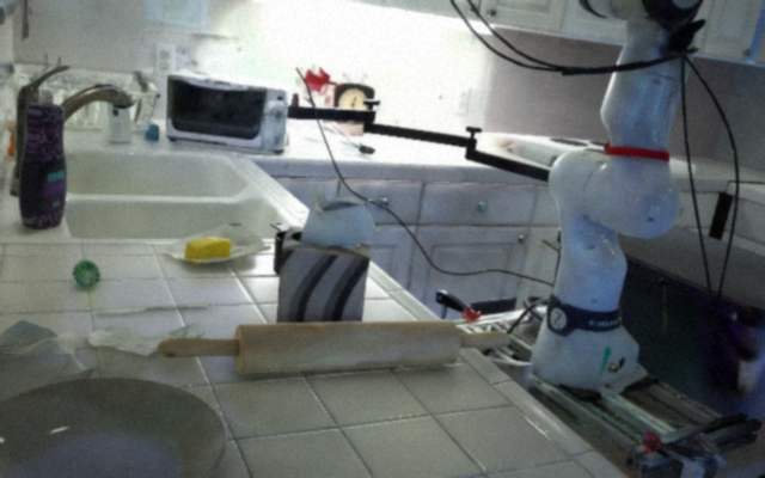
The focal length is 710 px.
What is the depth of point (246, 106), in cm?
214.1
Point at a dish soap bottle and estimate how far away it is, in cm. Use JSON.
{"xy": [48, 127], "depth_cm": 117.4}
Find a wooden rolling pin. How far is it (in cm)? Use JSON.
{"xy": [255, 341], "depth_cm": 80.8}
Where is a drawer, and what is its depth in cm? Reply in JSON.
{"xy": [453, 203], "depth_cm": 243.9}
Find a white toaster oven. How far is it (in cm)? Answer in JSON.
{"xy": [259, 110], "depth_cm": 214.7}
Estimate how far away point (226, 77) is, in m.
2.260
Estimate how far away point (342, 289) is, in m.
0.891
